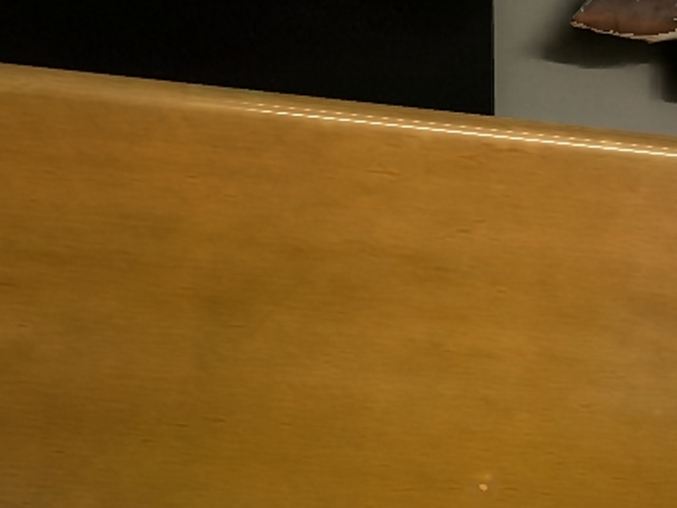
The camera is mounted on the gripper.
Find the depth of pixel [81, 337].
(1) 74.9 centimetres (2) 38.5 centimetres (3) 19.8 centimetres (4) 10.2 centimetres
(3) 19.8 centimetres
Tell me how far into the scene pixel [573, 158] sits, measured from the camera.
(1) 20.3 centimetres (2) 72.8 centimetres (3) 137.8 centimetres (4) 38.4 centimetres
(1) 20.3 centimetres
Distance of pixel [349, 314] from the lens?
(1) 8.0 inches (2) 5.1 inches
(1) 8.0 inches
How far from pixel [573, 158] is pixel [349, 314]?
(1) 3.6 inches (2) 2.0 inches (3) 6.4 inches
(2) 2.0 inches
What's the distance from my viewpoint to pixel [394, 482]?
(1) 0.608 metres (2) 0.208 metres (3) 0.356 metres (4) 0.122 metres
(2) 0.208 metres
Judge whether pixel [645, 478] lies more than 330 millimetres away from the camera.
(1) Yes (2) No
(2) No
